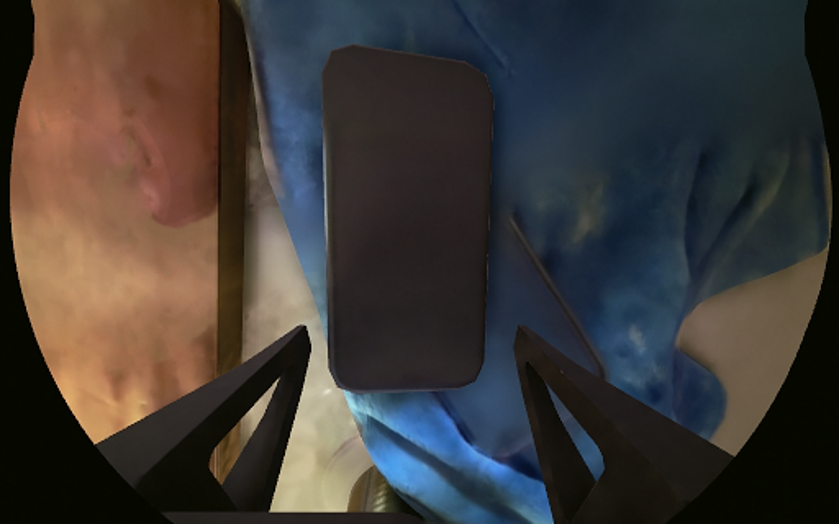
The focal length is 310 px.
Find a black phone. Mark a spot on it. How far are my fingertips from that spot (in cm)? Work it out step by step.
Where the fingertips would meet: at (412, 336), depth ≈ 13.3 cm
Black phone: at (408, 213), depth ≈ 14.1 cm
Ahead = object depth − fingertip depth = 14.1 − 13.3 = 0.8 cm
Right of the fingertips ≈ -0.2 cm
Down from the fingertips ≈ -5.4 cm
Distance = √(ahead² + right² + down²) = √(0.8² + (-0.2)² + (-5.4)²) = 5.5 cm
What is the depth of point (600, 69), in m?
0.147
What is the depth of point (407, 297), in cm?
14.6
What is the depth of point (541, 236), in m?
0.162
